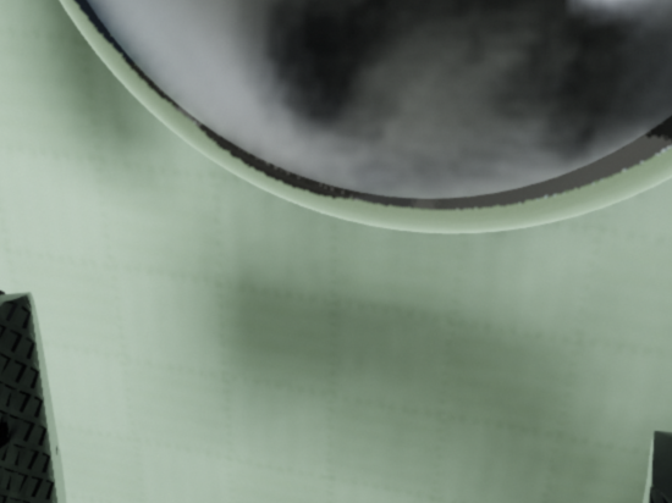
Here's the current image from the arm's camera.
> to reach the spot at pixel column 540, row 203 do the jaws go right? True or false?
true
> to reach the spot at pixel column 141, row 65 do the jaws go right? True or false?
false
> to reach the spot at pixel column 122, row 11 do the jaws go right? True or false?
false
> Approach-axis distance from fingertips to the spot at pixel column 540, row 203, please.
approximately 5 mm
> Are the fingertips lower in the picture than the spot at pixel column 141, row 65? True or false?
true
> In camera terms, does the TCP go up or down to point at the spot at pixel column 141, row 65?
up
